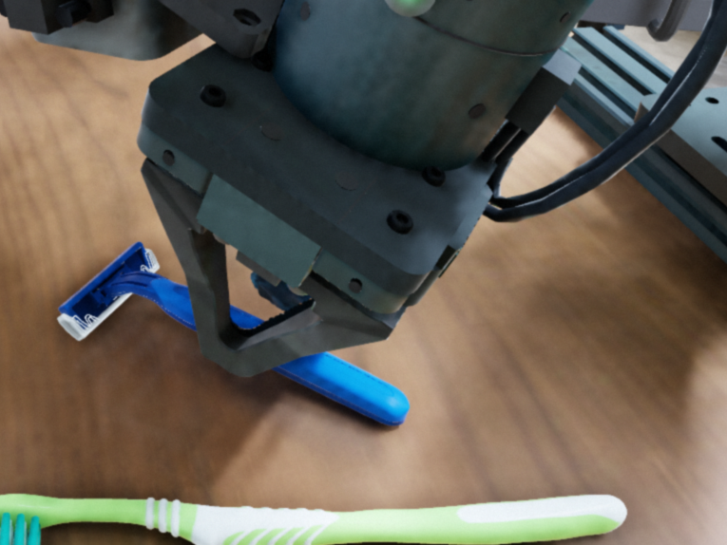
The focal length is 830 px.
farther item, the spot at pixel <267, 226> vs the blue razor @ <170, 302>: the blue razor @ <170, 302>
the spot at pixel <42, 434> depth: 23.7 cm
the spot at pixel <136, 456> depth estimate: 23.5 cm
farthest of the spot at pixel <246, 410> and the spot at pixel <178, 98>: the spot at pixel <246, 410>
